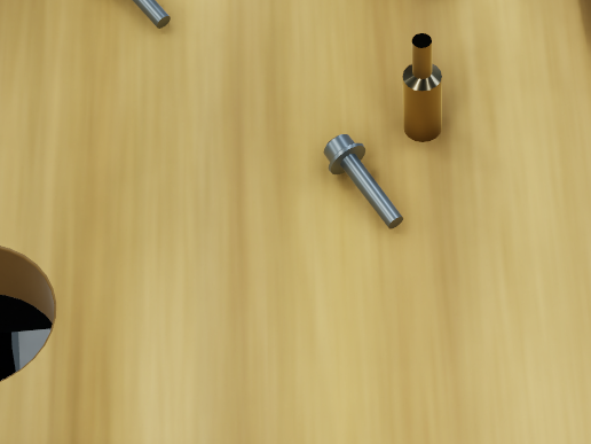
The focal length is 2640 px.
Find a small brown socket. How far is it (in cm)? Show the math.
Location: (416, 126)
Endpoints: (403, 87), (441, 87)
Size in the image = 441 − 403 = 38 px
Physical size ≈ 1.2 cm
Distance from the camera = focal length × physical size / size in the image = 2640 × 1.2 / 38 = 83.4 cm
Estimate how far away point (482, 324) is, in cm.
77.2
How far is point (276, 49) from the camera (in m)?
0.84
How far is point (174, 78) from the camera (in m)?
0.83
